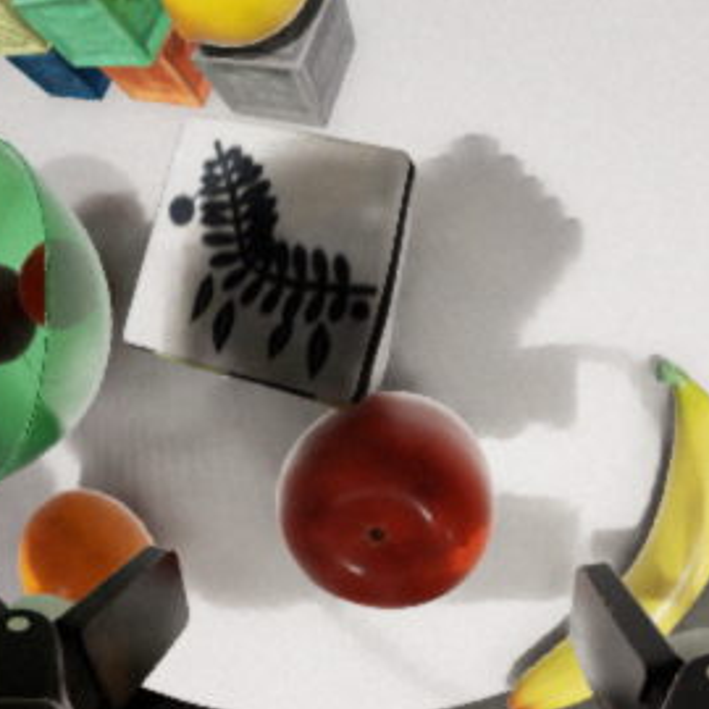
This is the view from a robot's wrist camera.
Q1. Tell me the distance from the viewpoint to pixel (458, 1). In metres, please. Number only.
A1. 0.200

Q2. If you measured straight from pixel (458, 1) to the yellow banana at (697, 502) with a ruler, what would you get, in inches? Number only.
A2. 10.9

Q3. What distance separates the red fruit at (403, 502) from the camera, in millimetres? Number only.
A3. 131

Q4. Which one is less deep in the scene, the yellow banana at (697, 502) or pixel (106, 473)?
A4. yellow banana at (697, 502)

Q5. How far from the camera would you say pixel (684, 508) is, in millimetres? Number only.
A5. 159

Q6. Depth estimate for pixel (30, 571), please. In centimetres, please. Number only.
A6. 15.7

